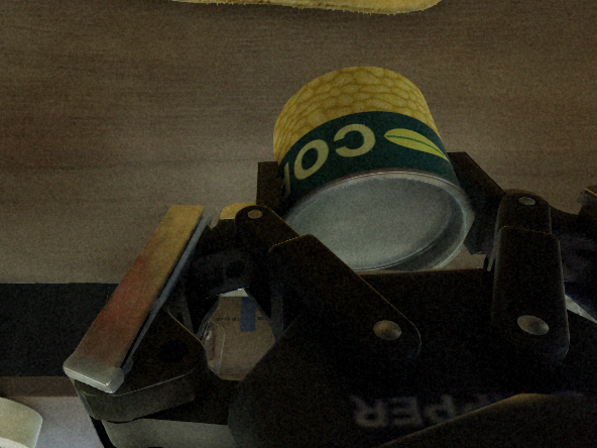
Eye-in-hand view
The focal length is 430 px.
distance camera the spot at pixel (536, 18)
(in inches)
Answer: 9.7
distance camera the spot at pixel (525, 170)
(in inches)
Answer: 13.1
what is distance of the spot at pixel (135, 304) to the camera
(in inches)
Answer: 3.3
how far apart the spot at pixel (17, 63) and the spot at pixel (72, 342)
(in inches)
Answer: 38.8
Of the two, the spot at pixel (135, 339) and the spot at pixel (440, 141), which one is farther back?
Answer: spot at pixel (440, 141)
